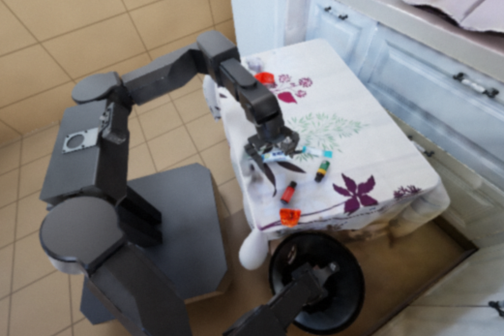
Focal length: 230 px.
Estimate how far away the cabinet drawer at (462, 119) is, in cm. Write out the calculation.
Real size ≈ 31.3 cm
Edges: (443, 148), (493, 77)
Size in the image = sqrt((493 - 443)^2 + (148 - 77)^2) = 87 px
Depth = focal length * real size / size in the image = 230 * 31.3 / 87 = 82.7 cm
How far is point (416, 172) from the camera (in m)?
0.675
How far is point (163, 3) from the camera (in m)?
1.652
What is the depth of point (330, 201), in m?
0.656
